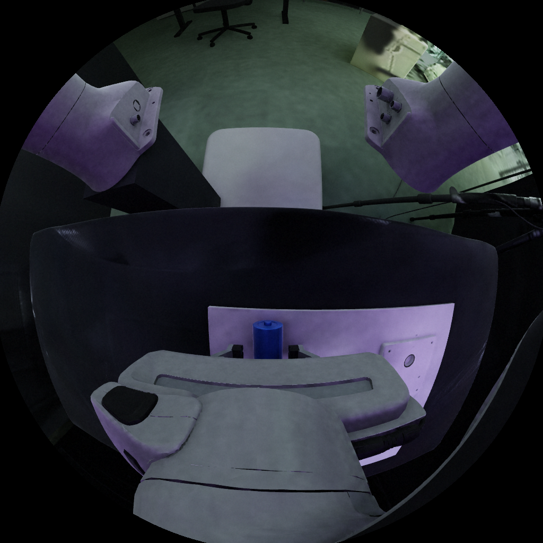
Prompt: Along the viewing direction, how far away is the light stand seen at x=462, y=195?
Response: 0.288 m

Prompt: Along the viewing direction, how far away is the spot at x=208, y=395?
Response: 0.066 m

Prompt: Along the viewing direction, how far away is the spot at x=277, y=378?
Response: 0.114 m

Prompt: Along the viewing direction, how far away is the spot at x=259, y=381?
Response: 0.110 m

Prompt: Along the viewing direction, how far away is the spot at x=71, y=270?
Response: 0.213 m

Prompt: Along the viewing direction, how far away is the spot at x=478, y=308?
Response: 0.226 m

